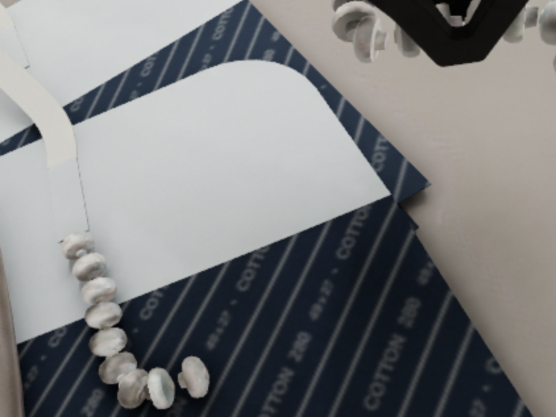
So how far away from us is point column 44, row 355 in this picture? Give it in cm.
Answer:
The range from the camera to point column 44, row 355 is 25.7 cm.
What's the z-distance of point column 95, row 242 from the camera? Give it in cm.
Answer:
From where the picture was taken, point column 95, row 242 is about 28.1 cm away.
depth of point column 71, row 111
Give it in cm.
Answer:
Relative to the camera, point column 71, row 111 sits at a depth of 33.3 cm.
Point column 148, row 53 — depth? Give it in cm.
Answer:
From the lens, point column 148, row 53 is about 34.2 cm away.
